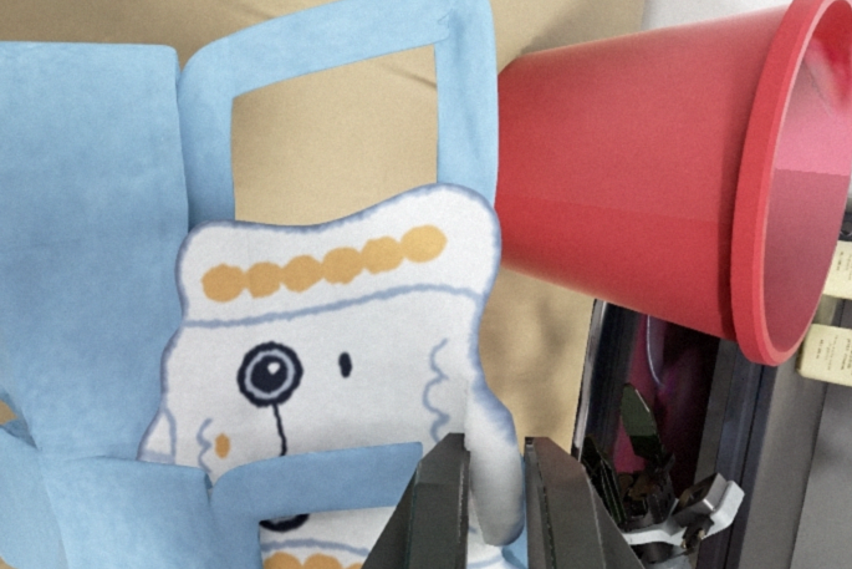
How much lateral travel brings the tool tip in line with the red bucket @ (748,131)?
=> 18.6 cm right.
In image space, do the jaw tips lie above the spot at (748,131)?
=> No.
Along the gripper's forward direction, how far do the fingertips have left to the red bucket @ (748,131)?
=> About 40.2 cm.
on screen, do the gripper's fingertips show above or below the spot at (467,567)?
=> Above.
